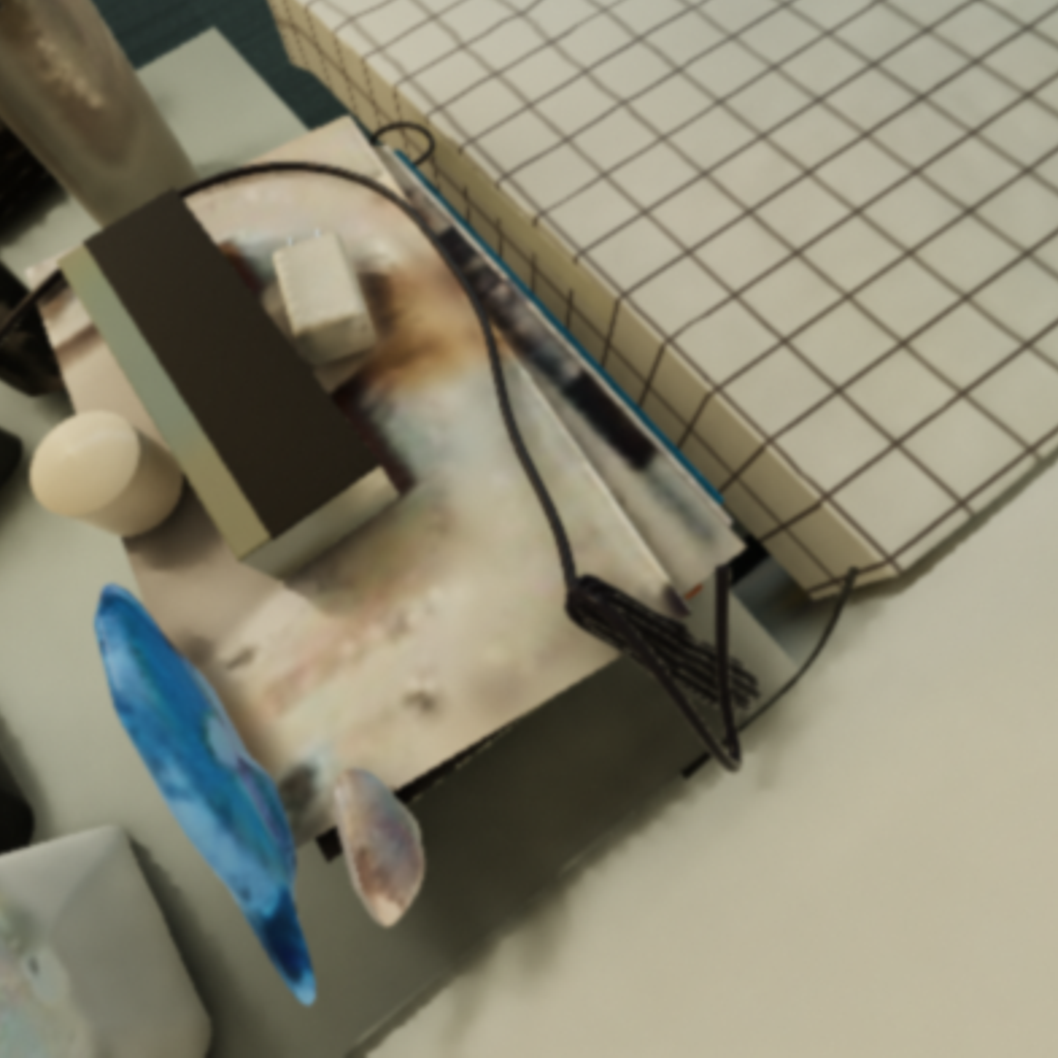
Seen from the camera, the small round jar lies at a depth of 20 centimeters.
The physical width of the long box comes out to 6 centimeters.
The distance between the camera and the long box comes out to 20 centimeters.
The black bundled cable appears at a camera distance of 21 centimeters.
